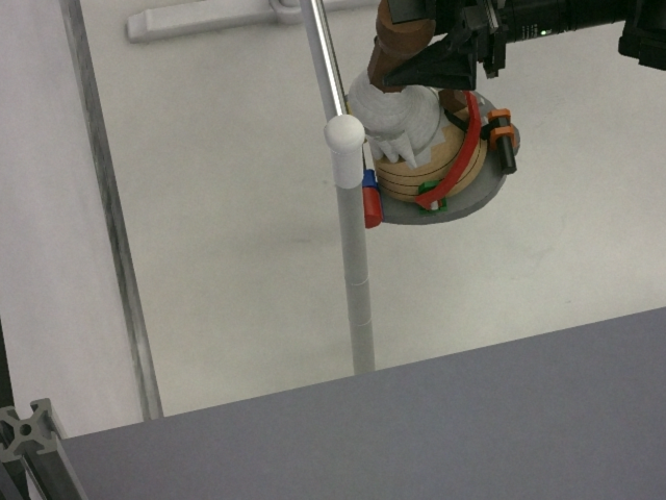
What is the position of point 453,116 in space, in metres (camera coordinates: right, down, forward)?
(0.108, -0.120, 1.760)

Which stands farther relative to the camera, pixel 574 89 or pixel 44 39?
pixel 574 89

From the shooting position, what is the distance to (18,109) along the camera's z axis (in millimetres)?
1427

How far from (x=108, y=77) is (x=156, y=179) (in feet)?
0.48

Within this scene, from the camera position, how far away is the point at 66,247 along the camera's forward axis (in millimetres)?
1579

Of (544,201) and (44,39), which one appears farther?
(544,201)

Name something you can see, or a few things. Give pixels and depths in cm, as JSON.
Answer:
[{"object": "band", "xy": [472, 129], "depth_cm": 175.8}, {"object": "pin", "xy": [505, 142], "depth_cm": 179.1}]

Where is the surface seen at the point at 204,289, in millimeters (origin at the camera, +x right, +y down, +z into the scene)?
(-135, 41, 2073)

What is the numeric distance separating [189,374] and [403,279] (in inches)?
9.60

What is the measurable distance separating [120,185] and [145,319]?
164mm

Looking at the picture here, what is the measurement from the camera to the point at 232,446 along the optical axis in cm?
106.4

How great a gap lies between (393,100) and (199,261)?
458mm

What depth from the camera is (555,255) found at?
2.07m

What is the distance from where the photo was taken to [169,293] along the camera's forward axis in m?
2.07

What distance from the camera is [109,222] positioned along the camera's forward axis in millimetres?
2142

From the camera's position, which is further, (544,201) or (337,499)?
(544,201)

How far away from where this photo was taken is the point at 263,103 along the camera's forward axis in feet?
7.13

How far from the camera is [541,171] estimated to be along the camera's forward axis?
2113 millimetres
